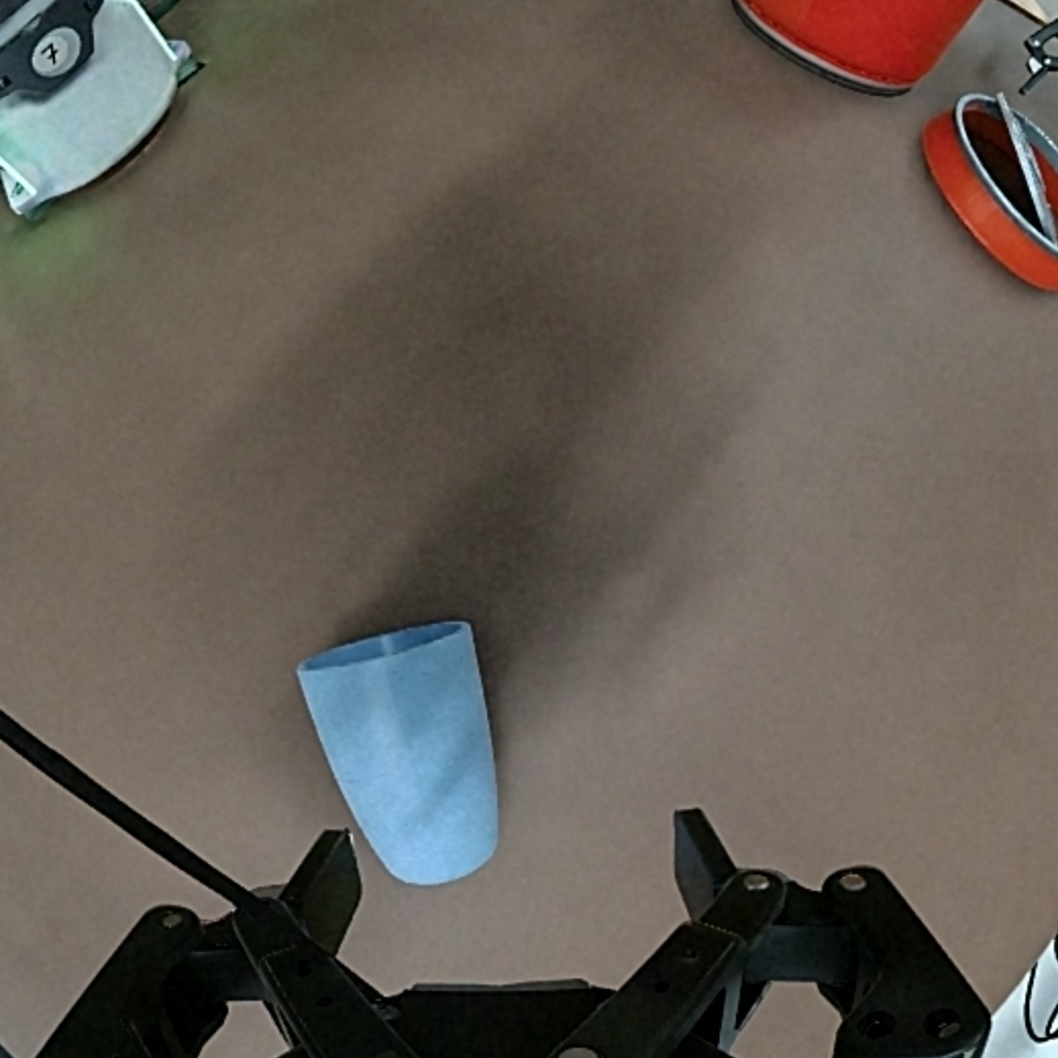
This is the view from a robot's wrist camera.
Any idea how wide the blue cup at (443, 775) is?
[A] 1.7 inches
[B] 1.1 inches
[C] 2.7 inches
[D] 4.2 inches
[C]
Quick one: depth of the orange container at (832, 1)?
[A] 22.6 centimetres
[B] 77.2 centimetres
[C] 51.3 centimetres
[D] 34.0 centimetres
[A]
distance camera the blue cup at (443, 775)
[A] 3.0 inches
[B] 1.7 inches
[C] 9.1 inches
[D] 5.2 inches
[C]
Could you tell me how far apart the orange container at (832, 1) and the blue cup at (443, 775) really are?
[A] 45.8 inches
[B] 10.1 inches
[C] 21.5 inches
[C]
